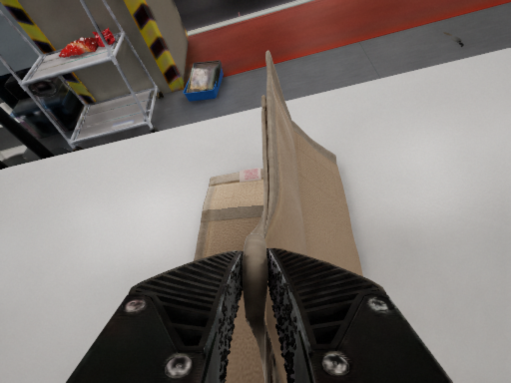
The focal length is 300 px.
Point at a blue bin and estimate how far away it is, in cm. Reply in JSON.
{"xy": [197, 88], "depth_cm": 189.4}
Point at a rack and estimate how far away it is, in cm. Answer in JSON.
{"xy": [123, 120], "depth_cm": 186.7}
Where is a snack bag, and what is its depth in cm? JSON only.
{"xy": [84, 42], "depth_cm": 160.2}
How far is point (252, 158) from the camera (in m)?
0.40
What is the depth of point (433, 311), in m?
0.25
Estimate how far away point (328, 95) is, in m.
0.44
